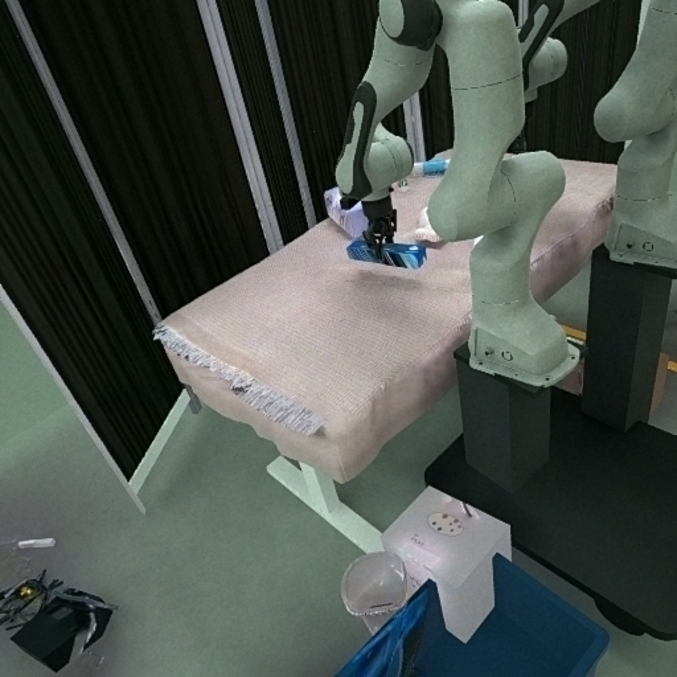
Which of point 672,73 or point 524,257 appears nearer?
point 524,257

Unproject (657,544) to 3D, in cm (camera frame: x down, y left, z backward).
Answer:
(49.7, -77.1, -135.4)

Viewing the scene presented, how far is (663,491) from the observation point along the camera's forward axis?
4.797 ft

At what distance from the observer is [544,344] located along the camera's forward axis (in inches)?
41.42

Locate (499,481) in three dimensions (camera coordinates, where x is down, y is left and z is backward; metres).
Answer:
(0.342, -0.383, -1.337)

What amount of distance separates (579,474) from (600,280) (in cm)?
53.7

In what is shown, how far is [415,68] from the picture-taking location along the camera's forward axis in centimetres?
101.0

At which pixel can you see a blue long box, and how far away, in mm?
(399, 254), 1410 mm

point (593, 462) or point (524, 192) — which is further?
point (593, 462)

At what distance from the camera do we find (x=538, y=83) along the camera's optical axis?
53.87 inches

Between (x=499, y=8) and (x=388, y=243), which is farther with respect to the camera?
(x=388, y=243)

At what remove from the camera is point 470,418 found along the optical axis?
1296 millimetres

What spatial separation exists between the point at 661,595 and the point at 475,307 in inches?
31.50

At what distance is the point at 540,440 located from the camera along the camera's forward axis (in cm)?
130.4

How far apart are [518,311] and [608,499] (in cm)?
72.8

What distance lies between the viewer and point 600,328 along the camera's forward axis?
150.8 cm

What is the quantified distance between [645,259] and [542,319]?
422 mm

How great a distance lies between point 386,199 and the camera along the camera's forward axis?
135.3 cm
